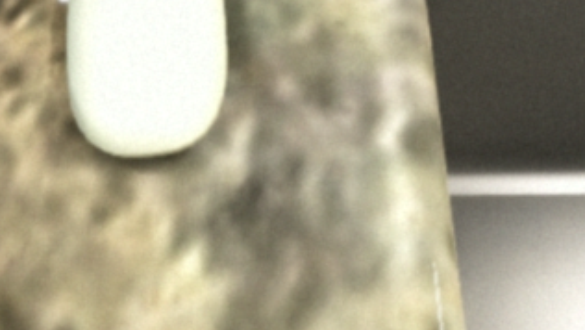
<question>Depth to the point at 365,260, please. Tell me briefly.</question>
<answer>About 0.105 m.</answer>
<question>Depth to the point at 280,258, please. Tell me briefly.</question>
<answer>About 0.106 m.</answer>
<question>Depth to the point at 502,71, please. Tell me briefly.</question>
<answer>About 0.221 m.</answer>
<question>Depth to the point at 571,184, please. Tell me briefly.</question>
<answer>About 0.264 m.</answer>
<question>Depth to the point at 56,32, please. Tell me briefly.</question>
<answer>About 0.135 m.</answer>
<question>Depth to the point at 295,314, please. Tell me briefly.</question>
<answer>About 0.101 m.</answer>
